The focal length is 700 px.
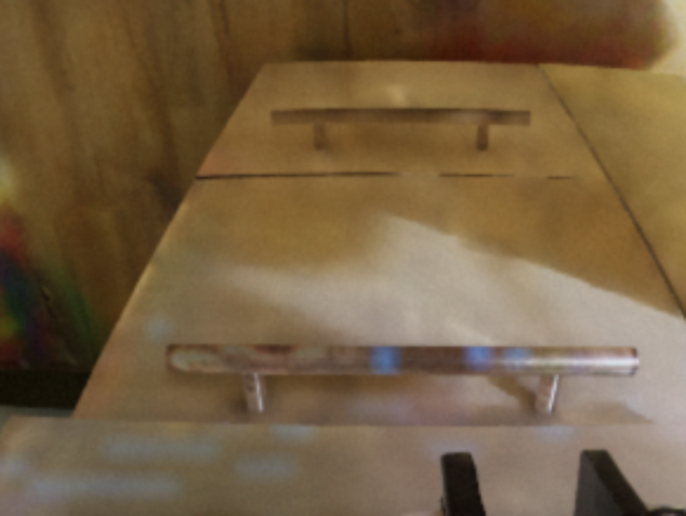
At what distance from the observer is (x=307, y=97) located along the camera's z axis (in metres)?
0.647

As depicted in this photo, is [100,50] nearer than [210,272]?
No

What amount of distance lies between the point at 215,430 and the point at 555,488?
11.6cm

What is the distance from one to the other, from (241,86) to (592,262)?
0.595 metres

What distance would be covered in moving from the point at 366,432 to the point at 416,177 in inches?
11.17

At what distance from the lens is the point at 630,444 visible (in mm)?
216

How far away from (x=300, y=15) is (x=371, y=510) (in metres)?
0.718

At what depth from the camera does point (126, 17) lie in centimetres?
82.2

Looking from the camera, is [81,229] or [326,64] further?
[81,229]

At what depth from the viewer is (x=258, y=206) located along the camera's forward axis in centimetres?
45.9

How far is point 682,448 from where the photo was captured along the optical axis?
0.212 meters

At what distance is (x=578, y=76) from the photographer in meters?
0.697

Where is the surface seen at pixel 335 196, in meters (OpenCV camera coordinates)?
(-0.005, -0.041, 0.465)

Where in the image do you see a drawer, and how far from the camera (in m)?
(390,114), 0.514 m

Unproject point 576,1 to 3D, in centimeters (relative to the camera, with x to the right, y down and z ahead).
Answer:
(27.7, -31.5, 77.4)

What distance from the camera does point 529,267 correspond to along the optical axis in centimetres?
38.2

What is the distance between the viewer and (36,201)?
0.970m

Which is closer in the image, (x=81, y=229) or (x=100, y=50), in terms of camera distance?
(x=100, y=50)
